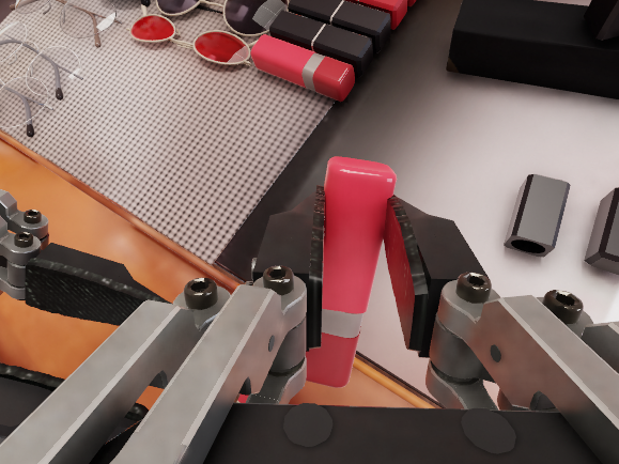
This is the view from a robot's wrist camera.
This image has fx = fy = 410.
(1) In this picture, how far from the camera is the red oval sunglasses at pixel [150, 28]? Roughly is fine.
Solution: around 34 cm
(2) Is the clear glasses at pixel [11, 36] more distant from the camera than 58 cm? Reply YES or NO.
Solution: NO
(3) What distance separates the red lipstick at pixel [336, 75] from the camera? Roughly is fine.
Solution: around 27 cm
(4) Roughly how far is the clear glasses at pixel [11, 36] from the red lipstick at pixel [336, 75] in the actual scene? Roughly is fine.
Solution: around 32 cm
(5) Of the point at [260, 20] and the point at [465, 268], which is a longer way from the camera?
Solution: the point at [260, 20]
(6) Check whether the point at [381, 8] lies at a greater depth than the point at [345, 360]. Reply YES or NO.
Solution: YES
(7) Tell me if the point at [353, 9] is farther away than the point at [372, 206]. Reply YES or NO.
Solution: YES
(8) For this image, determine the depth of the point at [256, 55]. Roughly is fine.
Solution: around 29 cm
